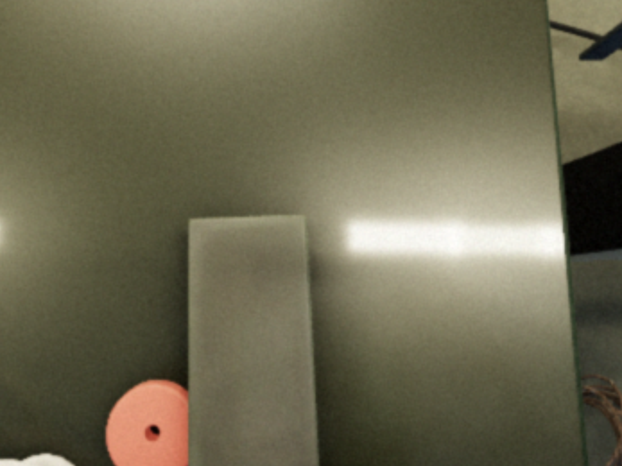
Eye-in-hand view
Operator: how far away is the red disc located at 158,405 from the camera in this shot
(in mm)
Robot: ~205 millimeters
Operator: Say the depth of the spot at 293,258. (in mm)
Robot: ~201 millimeters
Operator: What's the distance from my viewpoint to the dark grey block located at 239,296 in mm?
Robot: ~197 millimeters
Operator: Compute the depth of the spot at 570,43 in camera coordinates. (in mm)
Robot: ~1058 millimeters
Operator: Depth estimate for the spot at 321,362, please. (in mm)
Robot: ~224 millimeters
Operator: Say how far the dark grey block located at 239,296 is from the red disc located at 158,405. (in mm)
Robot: ~55 millimeters
